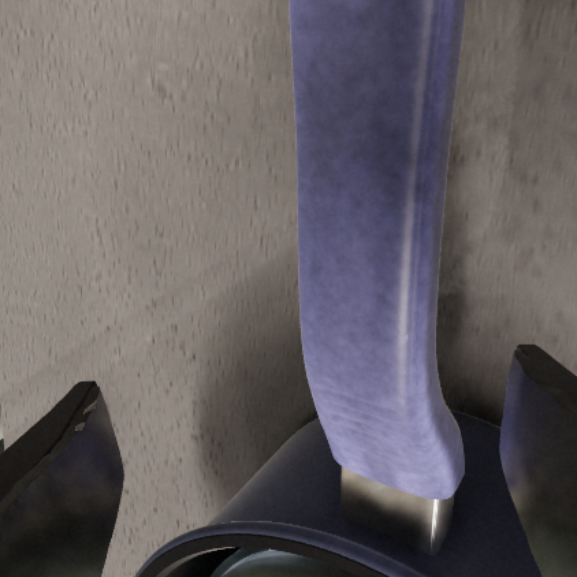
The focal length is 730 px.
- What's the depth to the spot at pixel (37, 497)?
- 91 millimetres
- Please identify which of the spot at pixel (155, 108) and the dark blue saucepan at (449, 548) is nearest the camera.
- the dark blue saucepan at (449, 548)
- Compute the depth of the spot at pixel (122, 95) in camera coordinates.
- 281 millimetres
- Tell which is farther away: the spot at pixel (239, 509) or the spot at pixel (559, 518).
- the spot at pixel (239, 509)
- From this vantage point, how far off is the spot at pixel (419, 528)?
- 192 millimetres
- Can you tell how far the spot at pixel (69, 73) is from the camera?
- 291 millimetres
